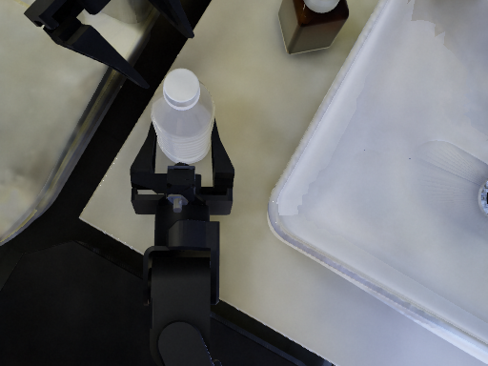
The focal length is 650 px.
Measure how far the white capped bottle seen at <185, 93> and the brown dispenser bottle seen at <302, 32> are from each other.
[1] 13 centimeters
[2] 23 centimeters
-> 2
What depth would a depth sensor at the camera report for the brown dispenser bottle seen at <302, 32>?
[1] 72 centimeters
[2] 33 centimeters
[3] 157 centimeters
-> 1
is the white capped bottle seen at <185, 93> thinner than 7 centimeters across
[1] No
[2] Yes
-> 2
